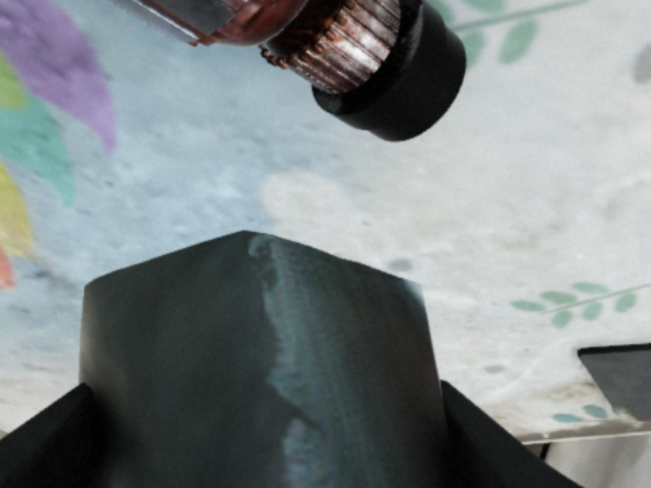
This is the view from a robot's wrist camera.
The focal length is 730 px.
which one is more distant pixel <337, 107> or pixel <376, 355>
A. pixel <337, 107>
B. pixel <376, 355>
A. pixel <337, 107>
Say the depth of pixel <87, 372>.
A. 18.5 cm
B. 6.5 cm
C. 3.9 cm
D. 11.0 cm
D. 11.0 cm
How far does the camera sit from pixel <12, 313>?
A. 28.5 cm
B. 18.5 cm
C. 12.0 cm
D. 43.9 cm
A. 28.5 cm
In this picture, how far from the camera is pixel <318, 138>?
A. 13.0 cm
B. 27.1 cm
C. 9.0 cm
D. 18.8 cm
D. 18.8 cm
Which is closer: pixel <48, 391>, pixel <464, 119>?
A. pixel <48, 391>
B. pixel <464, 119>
B. pixel <464, 119>
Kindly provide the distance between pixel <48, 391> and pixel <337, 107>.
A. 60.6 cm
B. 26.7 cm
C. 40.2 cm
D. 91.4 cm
B. 26.7 cm
